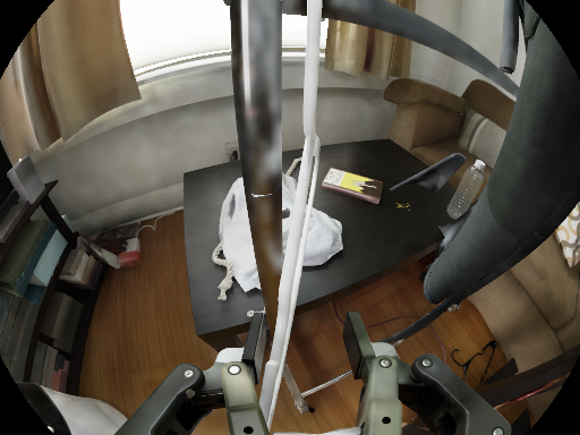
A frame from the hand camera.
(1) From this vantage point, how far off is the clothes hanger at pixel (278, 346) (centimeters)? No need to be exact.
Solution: 10
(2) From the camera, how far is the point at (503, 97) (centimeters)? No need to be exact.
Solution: 77
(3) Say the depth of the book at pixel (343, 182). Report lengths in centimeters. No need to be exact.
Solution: 62
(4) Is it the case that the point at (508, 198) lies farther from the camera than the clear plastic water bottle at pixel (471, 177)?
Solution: No.
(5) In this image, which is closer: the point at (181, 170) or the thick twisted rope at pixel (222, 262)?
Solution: thick twisted rope at pixel (222, 262)
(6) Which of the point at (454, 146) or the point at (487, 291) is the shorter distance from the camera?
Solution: point at (487, 291)
